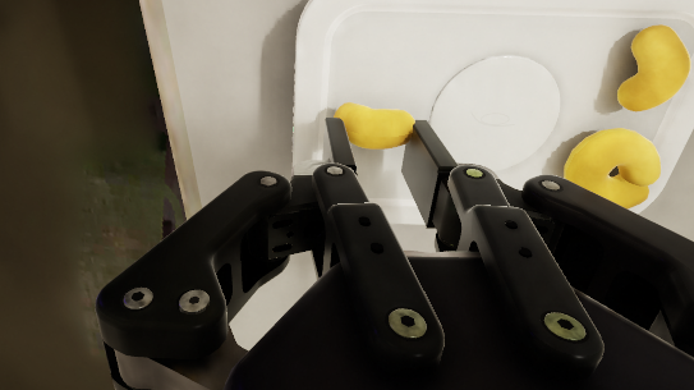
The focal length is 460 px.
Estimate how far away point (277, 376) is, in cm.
7.2
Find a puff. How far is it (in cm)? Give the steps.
Pixel: (381, 122)
Endpoints: (344, 123), (411, 133)
Size in the image = √((411 − 344)² + (133 − 123)²) = 68 px
True size ≈ 2.4 cm
Depth = focal length × true size / size in the image = 460 × 2.4 / 68 = 16.2 cm
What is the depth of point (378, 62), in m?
0.18
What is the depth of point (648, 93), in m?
0.16
